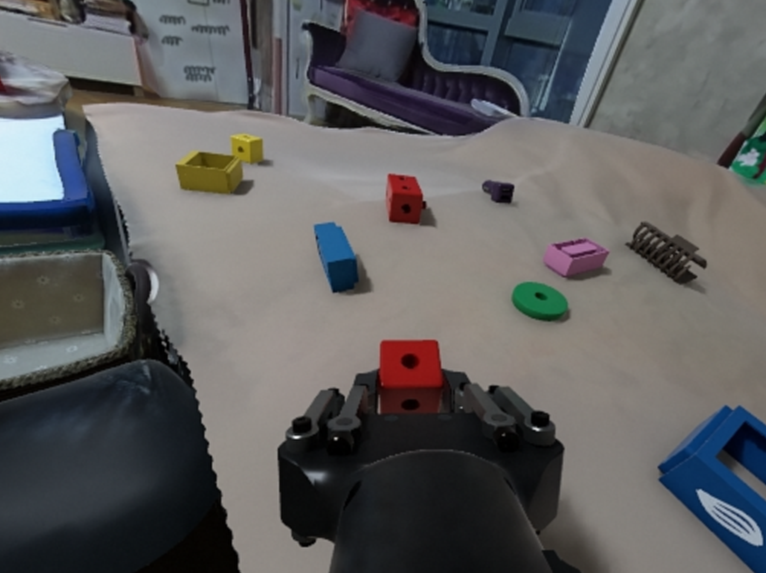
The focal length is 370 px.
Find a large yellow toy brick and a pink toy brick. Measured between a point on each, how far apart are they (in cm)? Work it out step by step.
Large yellow toy brick: pixel (193, 174), depth: about 46.8 cm
Pink toy brick: pixel (582, 256), depth: about 36.7 cm
Gap across the image: about 46.6 cm
Depth gap = 46.8 - 36.7 = 10.1 cm
Distance = sqrt(gap across the image^2 + depth gap^2) = sqrt(46.6^2 + 10.1^2) = 47.7 cm
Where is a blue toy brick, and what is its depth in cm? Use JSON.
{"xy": [336, 270], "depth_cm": 30.0}
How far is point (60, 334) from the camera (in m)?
0.393
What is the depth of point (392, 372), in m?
0.202
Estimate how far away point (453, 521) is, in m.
0.067
